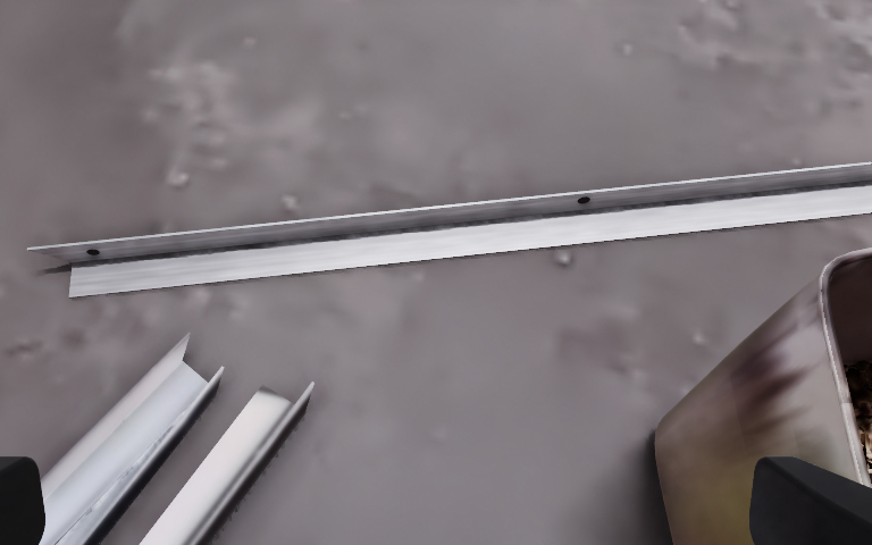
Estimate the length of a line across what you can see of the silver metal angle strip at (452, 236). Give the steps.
Real size ≈ 2.6 cm
Edge pixels: (449, 204), (454, 257)
Apparent size = √((454 - 449)² + (257 - 204)²) = 53 px
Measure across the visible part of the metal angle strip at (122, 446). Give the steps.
Real size ≈ 2.3 cm
Edge pixels: (97, 421), (136, 460)
Apparent size = √((136 - 97)² + (460 - 421)²) = 55 px
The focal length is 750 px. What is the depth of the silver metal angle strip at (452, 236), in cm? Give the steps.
Distance = focal length · real size / apparent size = 750 · 2.6 / 53 = 36.8 cm
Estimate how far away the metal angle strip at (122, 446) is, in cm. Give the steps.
Distance = focal length · real size / apparent size = 750 · 2.3 / 55 = 31.4 cm
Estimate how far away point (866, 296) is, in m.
0.215
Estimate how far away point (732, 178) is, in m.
0.359
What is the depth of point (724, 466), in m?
0.235
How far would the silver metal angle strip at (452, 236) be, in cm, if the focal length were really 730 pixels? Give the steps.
Distance = focal length · real size / apparent size = 730 · 2.6 / 53 = 35.8 cm
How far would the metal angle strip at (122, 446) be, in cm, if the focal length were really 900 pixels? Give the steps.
Distance = focal length · real size / apparent size = 900 · 2.3 / 55 = 37.6 cm
